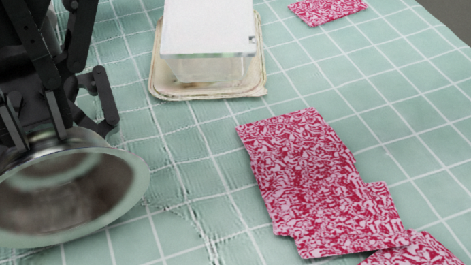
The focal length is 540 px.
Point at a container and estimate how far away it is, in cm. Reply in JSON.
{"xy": [207, 23], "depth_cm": 58.0}
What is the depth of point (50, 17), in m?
0.510
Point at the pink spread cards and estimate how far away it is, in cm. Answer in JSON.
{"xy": [383, 220], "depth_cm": 44.6}
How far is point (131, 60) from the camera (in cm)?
64.1
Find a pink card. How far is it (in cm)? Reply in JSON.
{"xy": [339, 3], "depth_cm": 69.4}
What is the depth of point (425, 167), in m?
0.495
